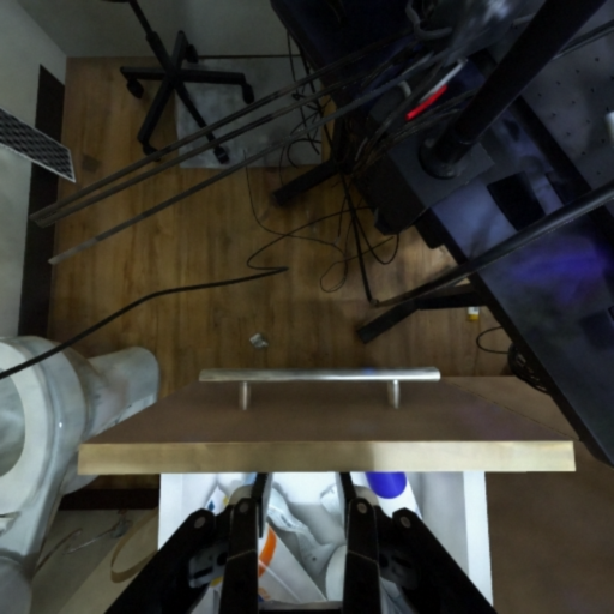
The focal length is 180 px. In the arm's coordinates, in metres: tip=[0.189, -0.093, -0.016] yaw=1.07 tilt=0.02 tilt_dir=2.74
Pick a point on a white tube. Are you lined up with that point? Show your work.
White tube: pixel (314, 553)
Spot straight below the gripper: (304, 455)
Offset right in the picture ≈ 0.009 m
Offset up in the picture ≈ -0.125 m
Picture right, in the arm's axes = (cos(yaw), sin(yaw)) = (cos(1.07), sin(1.07)) = (0.480, 0.877)
Picture up, in the arm's axes = (-sin(yaw), cos(yaw)) = (-0.877, 0.480)
Move = offset right × picture right + offset up × picture up = 0.009 × (0.480, 0.877) + (-0.125) × (-0.877, 0.480) = (0.114, -0.052) m
Target = tip + move = (0.189, -0.093) + (0.114, -0.052) = (0.303, -0.145) m
Length of the move = √(0.114² + (-0.052)²) = 0.125 m
Lined up (within 0.02 m)? 0.125 ≥ 0.02, so no
